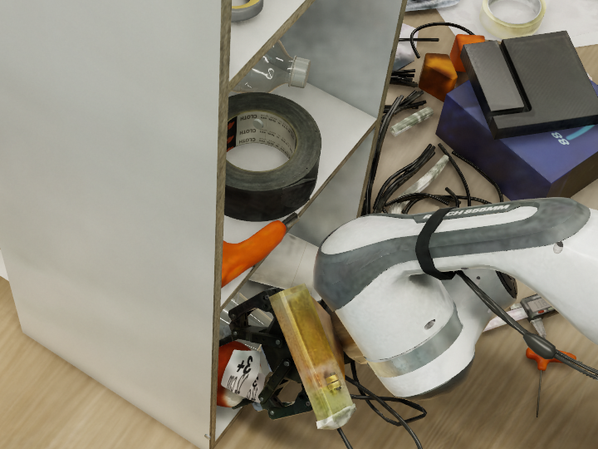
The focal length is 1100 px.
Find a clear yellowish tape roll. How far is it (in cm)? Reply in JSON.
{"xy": [511, 30], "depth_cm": 161.1}
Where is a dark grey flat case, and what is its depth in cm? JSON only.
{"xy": [512, 100], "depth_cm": 143.8}
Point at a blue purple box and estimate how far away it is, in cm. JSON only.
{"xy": [518, 161], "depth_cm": 142.8}
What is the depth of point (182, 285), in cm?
103.5
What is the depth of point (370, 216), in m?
1.00
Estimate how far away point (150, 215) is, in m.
0.97
